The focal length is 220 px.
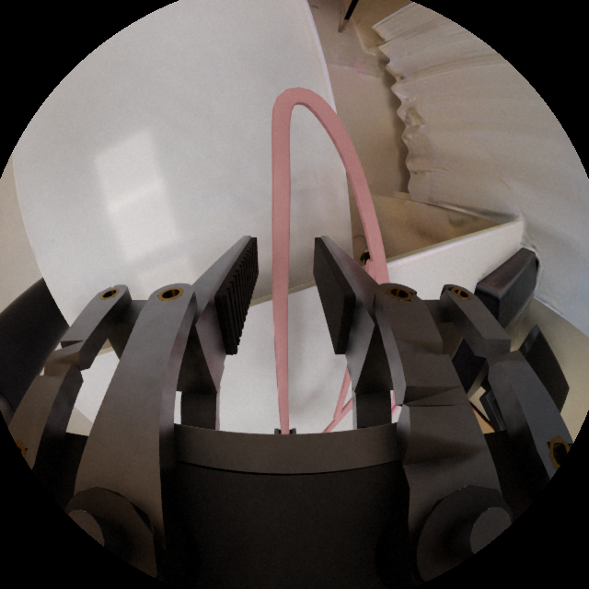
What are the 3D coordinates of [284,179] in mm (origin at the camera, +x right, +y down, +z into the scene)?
(-5, -59, 100)

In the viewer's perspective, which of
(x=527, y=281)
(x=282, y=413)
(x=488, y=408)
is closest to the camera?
(x=282, y=413)

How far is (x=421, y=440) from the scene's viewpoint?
1.6 centimetres

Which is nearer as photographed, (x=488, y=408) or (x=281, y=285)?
(x=281, y=285)

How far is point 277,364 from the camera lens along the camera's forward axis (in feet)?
0.512

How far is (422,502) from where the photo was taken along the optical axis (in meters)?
0.010

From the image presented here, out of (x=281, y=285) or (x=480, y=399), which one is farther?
(x=480, y=399)

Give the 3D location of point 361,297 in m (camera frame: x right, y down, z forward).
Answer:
(0.016, 0.001, 0.051)

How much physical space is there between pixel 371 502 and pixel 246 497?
0.040 feet

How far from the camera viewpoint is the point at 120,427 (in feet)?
0.048

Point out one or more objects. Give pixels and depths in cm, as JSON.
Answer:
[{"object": "pink hanger", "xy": [309, 96], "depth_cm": 8.0}]

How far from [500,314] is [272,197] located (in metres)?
0.507

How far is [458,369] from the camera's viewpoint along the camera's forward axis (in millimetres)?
458

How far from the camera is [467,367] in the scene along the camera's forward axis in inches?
16.65

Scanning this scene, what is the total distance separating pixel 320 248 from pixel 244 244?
0.109ft

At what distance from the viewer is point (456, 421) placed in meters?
0.016

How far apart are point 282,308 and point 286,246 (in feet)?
0.130

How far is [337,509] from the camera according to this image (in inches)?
0.52
